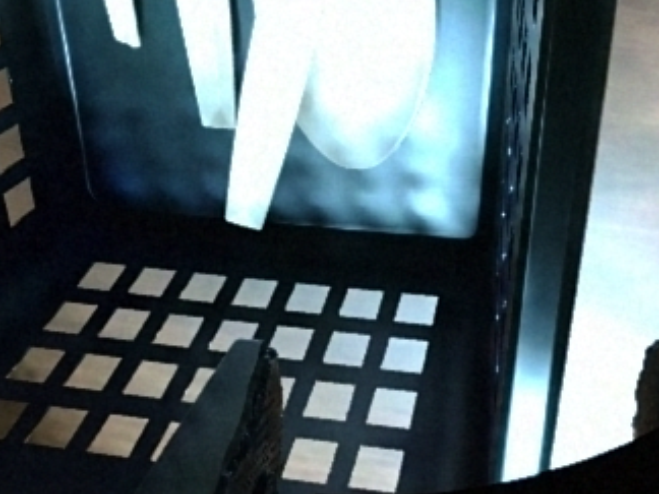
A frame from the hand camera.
Query: The dark basket at pixel (96,129) is how far from the camera? Use metres. Answer in JSON.
Result: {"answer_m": 0.215}
Query: Verify: point (224,224) has smaller depth from the camera than point (251,163). Answer in JSON.
Result: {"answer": false}
Query: Which of point (7,291) or point (163,419) is the shorter distance from the camera? Answer in JSON.
Result: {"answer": "point (163,419)"}
Query: Distance, point (251,163) to the dark basket at pixel (96,129)? Use metres. Answer in JSON.
Result: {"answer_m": 0.052}
Query: what is distance of point (369,460) to the camera
Use metres. Answer in JSON.
Result: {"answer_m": 0.250}
